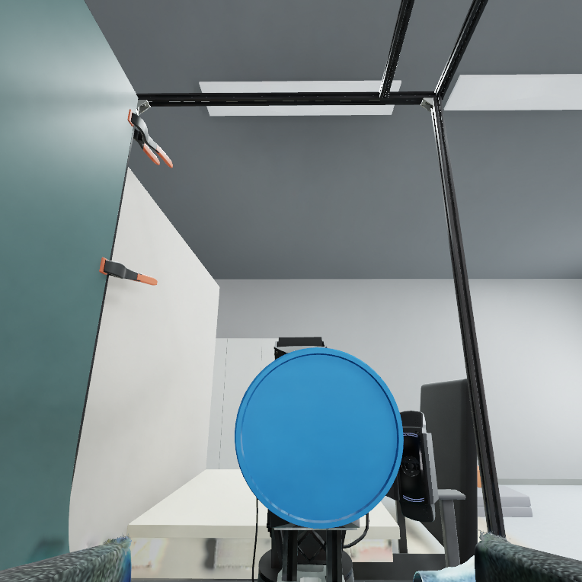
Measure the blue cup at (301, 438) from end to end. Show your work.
Actual size ≈ 5.6 cm
Edge pixels: (234, 438), (403, 438)
Apparent size = 403 - 234 = 169 px
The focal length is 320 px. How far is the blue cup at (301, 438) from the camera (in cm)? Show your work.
Depth = focal length * actual size / apparent size = 320 * 5.6 / 169 = 10.6 cm
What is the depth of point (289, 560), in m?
0.218
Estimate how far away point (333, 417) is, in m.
0.109
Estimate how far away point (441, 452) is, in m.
1.131
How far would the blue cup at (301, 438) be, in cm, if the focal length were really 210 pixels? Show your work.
Depth = focal length * actual size / apparent size = 210 * 5.6 / 169 = 7.0 cm
